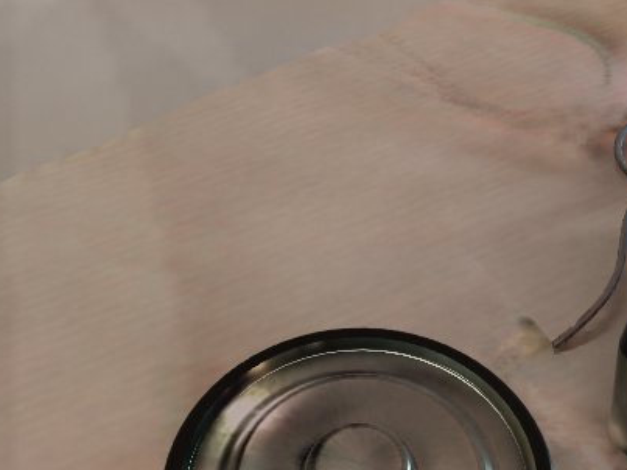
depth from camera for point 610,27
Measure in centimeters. It's roughly 22.8 centimeters from the lens.
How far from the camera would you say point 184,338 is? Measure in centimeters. The camera is 17.1 centimeters from point 184,338.
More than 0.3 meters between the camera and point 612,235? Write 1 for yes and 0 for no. 0
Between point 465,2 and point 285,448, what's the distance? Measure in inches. That's roughly 6.7 inches.
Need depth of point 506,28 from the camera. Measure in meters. I'd estimate 0.229 meters.
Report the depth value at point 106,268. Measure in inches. Estimated at 7.2 inches.
